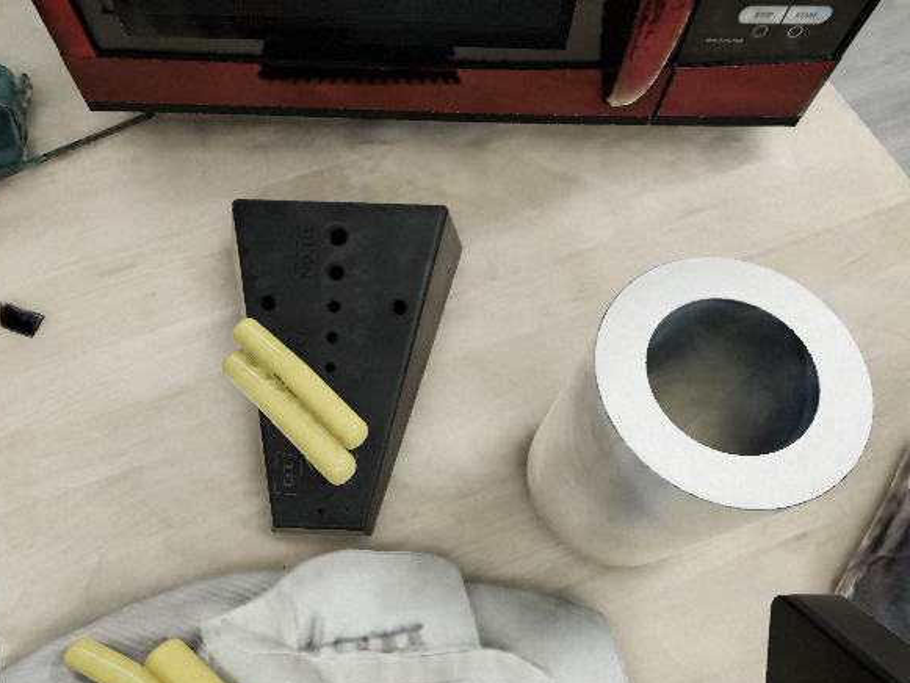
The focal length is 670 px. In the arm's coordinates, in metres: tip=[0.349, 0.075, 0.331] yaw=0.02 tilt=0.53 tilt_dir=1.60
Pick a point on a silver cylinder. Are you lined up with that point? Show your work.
Silver cylinder: at (718, 409)
Going straight down, the gripper lands at: (403, 647)
Offset right in the image ~ 0.150 m
Offset up in the image ~ 0.105 m
Image right, in the arm's axes = (cos(yaw), sin(yaw)) = (cos(0.02), sin(0.02)) = (1.000, 0.020)
Image up, in the arm's axes = (-sin(yaw), cos(yaw)) = (-0.020, 1.000)
Move = offset right * image right + offset up * image up = 0.150 * (1.000, 0.020) + 0.105 * (-0.020, 1.000) = (0.148, 0.108) m
Target = tip + move = (0.349, 0.075) + (0.148, 0.108) = (0.497, 0.183) m
Length of the move = sqrt(0.148**2 + 0.108**2) = 0.183 m
Lined up (within 0.02 m)? 0.183 >= 0.02, so no
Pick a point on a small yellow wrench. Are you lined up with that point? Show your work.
Small yellow wrench: at (138, 680)
Going straight down, the gripper lands at: (403, 647)
Offset right in the image ~ -0.122 m
Offset up in the image ~ -0.015 m
Image right, in the arm's axes = (cos(yaw), sin(yaw)) = (cos(0.02), sin(0.02)) = (1.000, 0.020)
Image up, in the arm's axes = (-sin(yaw), cos(yaw)) = (-0.020, 1.000)
Move = offset right * image right + offset up * image up = -0.122 * (1.000, 0.020) + (-0.015) * (-0.020, 1.000) = (-0.122, -0.017) m
Target = tip + move = (0.349, 0.075) + (-0.122, -0.017) = (0.227, 0.058) m
Length of the move = sqrt((-0.122)**2 + (-0.017)**2) = 0.123 m
Lined up (within 0.02 m)? 0.123 >= 0.02, so no
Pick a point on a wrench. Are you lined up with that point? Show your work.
Wrench: at (174, 664)
Going straight down, the gripper lands at: (403, 647)
Offset right in the image ~ -0.107 m
Offset up in the image ~ -0.008 m
Image right, in the arm's axes = (cos(yaw), sin(yaw)) = (cos(0.02), sin(0.02)) = (1.000, 0.020)
Image up, in the arm's axes = (-sin(yaw), cos(yaw)) = (-0.020, 1.000)
Move = offset right * image right + offset up * image up = -0.107 * (1.000, 0.020) + (-0.008) * (-0.020, 1.000) = (-0.107, -0.010) m
Target = tip + move = (0.349, 0.075) + (-0.107, -0.010) = (0.242, 0.065) m
Length of the move = sqrt((-0.107)**2 + (-0.010)**2) = 0.107 m
Lined up (within 0.02 m)? 0.107 >= 0.02, so no
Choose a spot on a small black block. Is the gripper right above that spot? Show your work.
Small black block: at (28, 325)
Going straight down, the gripper lands at: (403, 647)
Offset right in the image ~ -0.237 m
Offset up in the image ~ 0.189 m
Image right, in the arm's axes = (cos(yaw), sin(yaw)) = (cos(0.02), sin(0.02)) = (1.000, 0.020)
Image up, in the arm's axes = (-sin(yaw), cos(yaw)) = (-0.020, 1.000)
Move = offset right * image right + offset up * image up = -0.237 * (1.000, 0.020) + 0.189 * (-0.020, 1.000) = (-0.241, 0.184) m
Target = tip + move = (0.349, 0.075) + (-0.241, 0.184) = (0.108, 0.259) m
Length of the move = sqrt((-0.241)**2 + 0.184**2) = 0.303 m
Lined up (within 0.02 m)? 0.303 >= 0.02, so no
